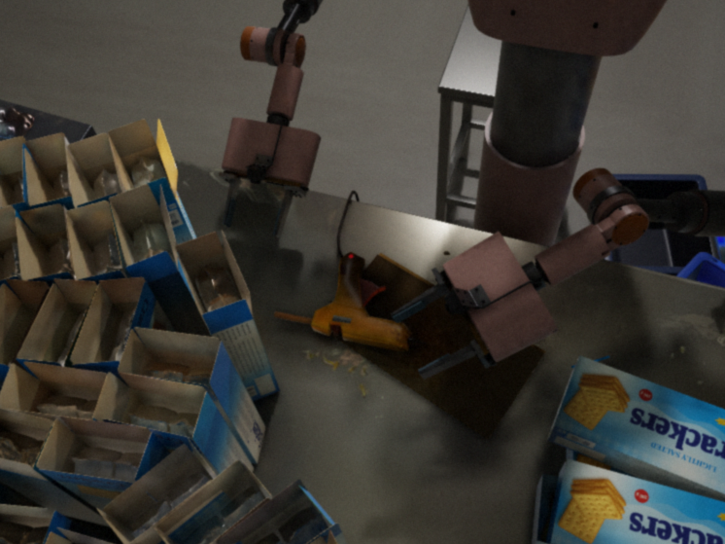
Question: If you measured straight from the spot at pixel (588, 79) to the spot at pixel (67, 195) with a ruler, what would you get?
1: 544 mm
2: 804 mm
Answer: 2

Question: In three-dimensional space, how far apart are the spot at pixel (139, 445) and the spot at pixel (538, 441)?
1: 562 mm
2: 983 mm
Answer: 1

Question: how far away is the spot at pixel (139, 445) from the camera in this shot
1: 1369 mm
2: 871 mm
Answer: 2

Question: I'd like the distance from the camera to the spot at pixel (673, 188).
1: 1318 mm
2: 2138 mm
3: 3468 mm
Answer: 2

